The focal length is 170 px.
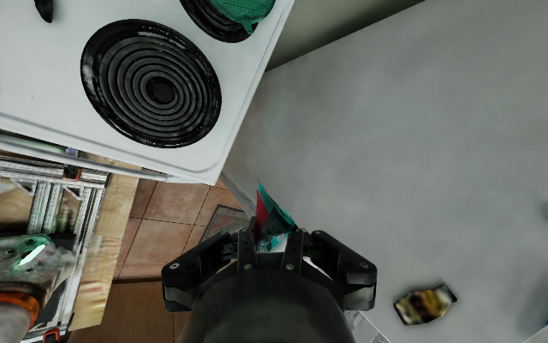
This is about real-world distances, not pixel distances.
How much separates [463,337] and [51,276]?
0.772m

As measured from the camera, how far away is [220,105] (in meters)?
0.431

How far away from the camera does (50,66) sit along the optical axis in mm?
284

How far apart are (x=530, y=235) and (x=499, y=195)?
2.01 inches

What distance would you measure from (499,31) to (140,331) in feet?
5.726

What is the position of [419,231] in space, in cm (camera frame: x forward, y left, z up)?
(28.3, -24.3, -9.9)

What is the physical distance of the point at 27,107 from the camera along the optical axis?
0.284 m

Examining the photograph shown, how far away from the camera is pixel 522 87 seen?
24.4 cm

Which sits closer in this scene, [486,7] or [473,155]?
[473,155]

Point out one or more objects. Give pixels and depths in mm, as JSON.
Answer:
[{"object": "black kitchen utensil", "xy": [46, 9], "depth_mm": 252}, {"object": "burner", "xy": [165, 93], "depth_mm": 366}, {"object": "fridge magnet", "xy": [412, 312], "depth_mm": 258}, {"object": "refrigerator door", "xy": [247, 208], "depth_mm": 723}]

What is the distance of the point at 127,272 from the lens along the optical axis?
4.028ft

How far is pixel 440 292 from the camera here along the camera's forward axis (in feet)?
0.796

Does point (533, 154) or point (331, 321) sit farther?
point (533, 154)

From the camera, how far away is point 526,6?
26.6cm

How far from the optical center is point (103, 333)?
0.893 metres

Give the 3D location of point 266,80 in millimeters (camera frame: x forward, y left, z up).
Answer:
(1005, 43, 538)

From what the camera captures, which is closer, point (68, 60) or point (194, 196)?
point (68, 60)

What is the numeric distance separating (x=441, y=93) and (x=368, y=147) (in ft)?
0.494
